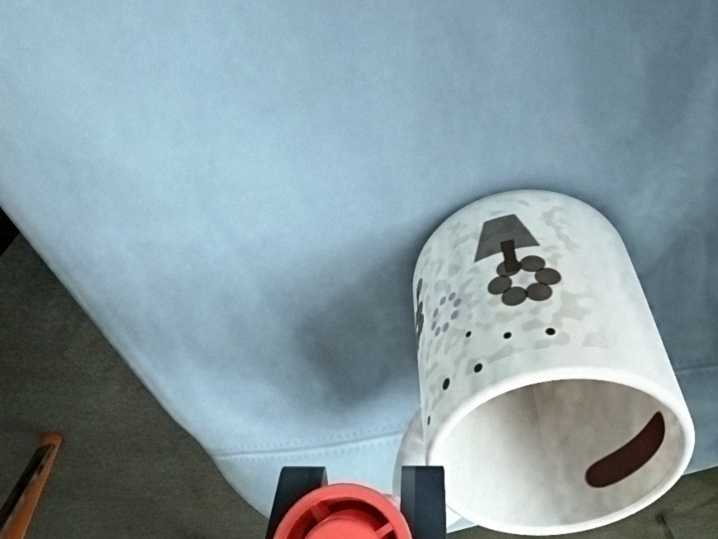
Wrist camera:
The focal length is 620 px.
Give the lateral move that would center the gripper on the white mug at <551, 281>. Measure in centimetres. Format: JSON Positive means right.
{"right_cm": 5.4}
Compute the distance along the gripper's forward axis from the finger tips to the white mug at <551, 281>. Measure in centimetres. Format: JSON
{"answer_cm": 10.1}
